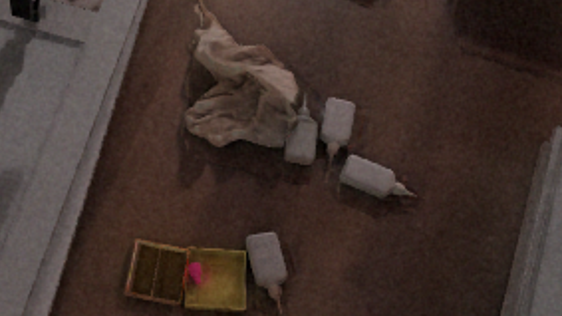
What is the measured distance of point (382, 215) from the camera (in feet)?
3.73

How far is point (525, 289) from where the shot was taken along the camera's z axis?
1045 mm

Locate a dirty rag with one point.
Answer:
[227,114]

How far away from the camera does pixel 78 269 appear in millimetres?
1027

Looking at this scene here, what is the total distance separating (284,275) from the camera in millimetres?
1055

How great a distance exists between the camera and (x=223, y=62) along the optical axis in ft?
3.76

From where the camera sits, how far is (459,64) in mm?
1269

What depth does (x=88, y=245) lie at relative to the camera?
104.3cm

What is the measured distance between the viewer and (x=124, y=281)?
3.384ft

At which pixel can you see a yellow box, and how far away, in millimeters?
(155, 275), 1029 millimeters
